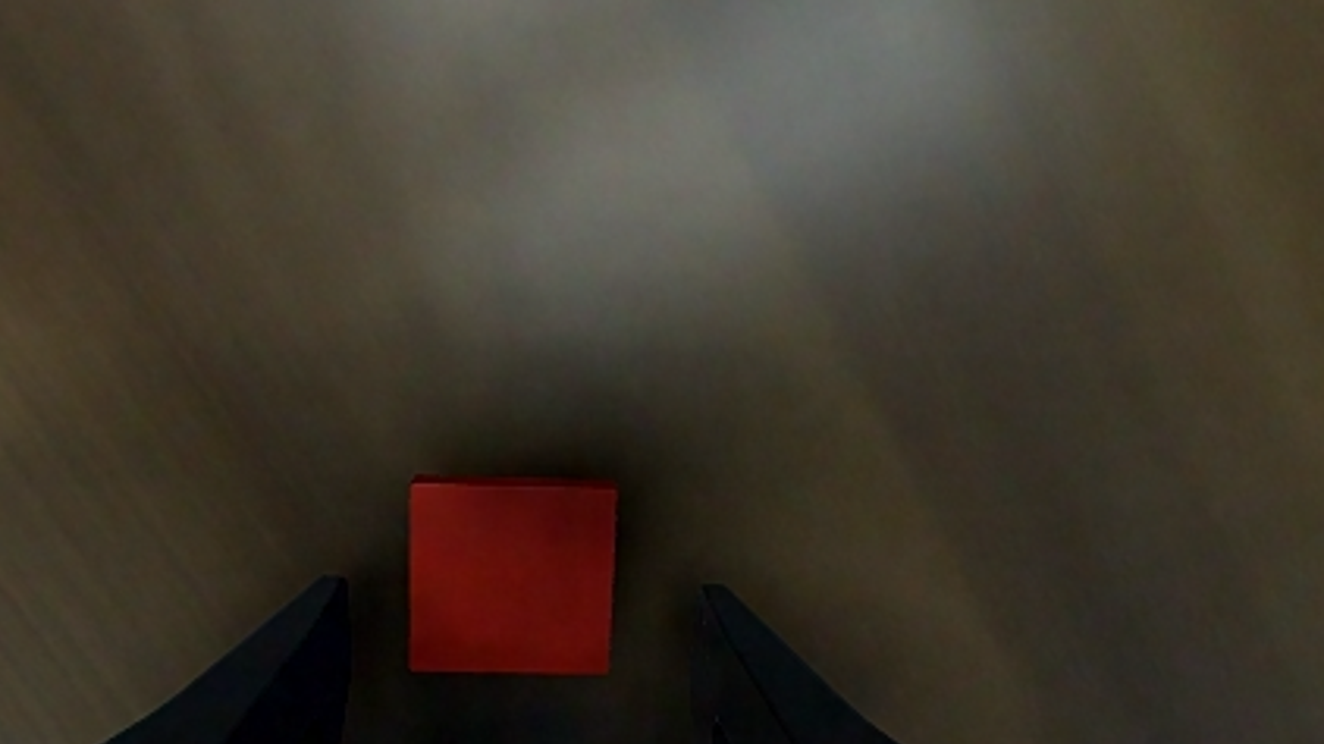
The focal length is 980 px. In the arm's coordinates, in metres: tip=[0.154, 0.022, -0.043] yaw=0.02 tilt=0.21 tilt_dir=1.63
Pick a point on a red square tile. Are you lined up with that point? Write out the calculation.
Red square tile: at (475, 569)
Going straight down, the gripper lands at: (526, 575)
Gap right in the image ≈ -0.006 m
Gap up in the image ≈ 0.001 m
Image right, in the arm's axes = (cos(yaw), sin(yaw)) = (cos(0.02), sin(0.02)) = (1.000, 0.020)
Image up, in the arm's axes = (-sin(yaw), cos(yaw)) = (-0.020, 1.000)
Move = gap right × image right + gap up × image up = -0.006 × (1.000, 0.020) + 0.001 × (-0.020, 1.000) = (-0.006, 0.001) m
Target = tip + move = (0.154, 0.022) + (-0.006, 0.001) = (0.148, 0.023) m
Distance to move = √((-0.006)² + 0.001²) = 0.006 m
Lined up (within 0.02 m)? 0.006 < 0.02, so yes
